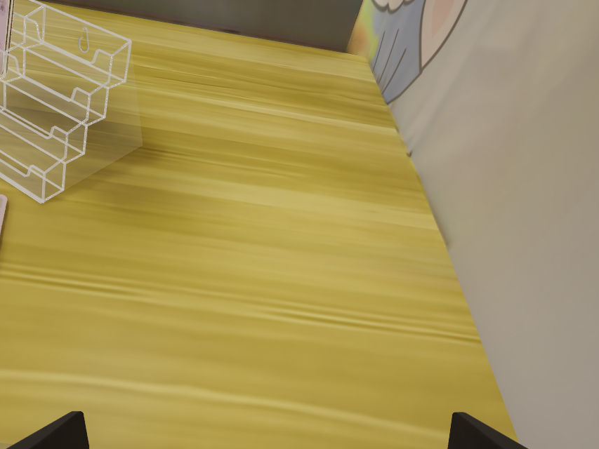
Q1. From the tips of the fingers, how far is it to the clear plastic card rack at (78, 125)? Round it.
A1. 25 cm.

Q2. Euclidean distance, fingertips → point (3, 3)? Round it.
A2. It measures 36 cm.

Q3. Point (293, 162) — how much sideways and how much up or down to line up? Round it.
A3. Shift it 3 cm right and 5 cm up.

